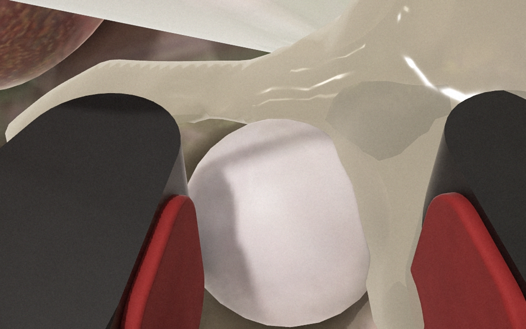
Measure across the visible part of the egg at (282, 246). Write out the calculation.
True span: about 4.2 cm
Edge pixels: (261, 120), (296, 326)
Span in pixels = sqrt((296 - 261)^2 + (326 - 120)^2) = 209 px
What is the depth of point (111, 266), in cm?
7.6
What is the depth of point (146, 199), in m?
0.084
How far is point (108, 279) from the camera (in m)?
0.075
